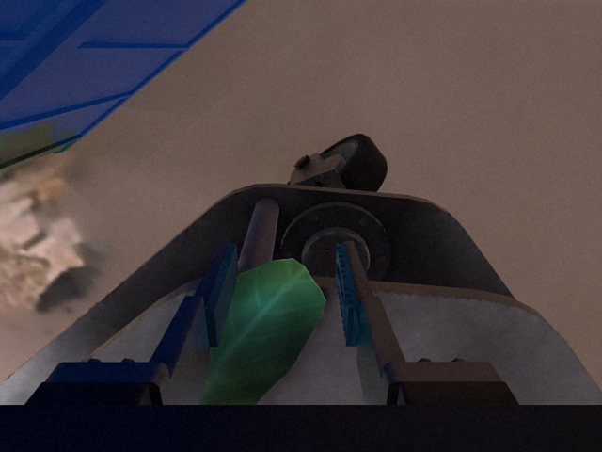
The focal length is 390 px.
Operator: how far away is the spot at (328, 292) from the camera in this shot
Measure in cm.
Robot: 18.8 cm.
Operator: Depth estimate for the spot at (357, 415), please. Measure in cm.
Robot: 7.5 cm.
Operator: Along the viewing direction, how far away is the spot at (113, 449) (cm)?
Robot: 6.9 cm.
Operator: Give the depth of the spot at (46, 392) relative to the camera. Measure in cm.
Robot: 8.4 cm.
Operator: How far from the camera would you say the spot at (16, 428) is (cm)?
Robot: 7.3 cm.
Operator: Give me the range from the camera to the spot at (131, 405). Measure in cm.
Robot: 7.7 cm.
